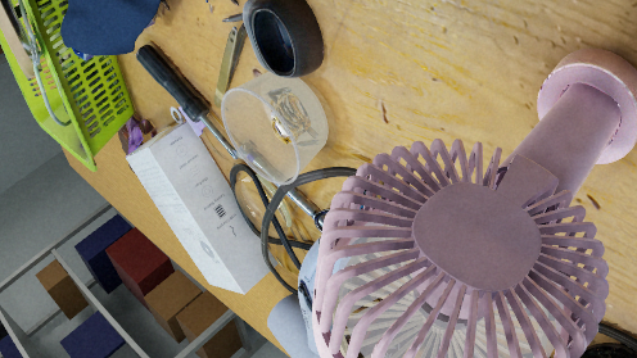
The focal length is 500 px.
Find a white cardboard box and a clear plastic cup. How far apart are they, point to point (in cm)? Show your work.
White cardboard box: at (157, 166), depth ≈ 42.5 cm
Clear plastic cup: at (239, 117), depth ≈ 32.8 cm
Difference across the image ≈ 9.1 cm
Depth difference = 42.5 - 32.8 = 9.7 cm
Total distance = √(difference across the image² + depth difference²) = √(9.1² + 9.7²) = 13.3 cm
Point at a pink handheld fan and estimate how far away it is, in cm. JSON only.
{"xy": [464, 262], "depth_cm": 9.8}
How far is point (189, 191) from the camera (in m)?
0.438
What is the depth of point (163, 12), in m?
0.360
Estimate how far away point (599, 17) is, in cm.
15.4
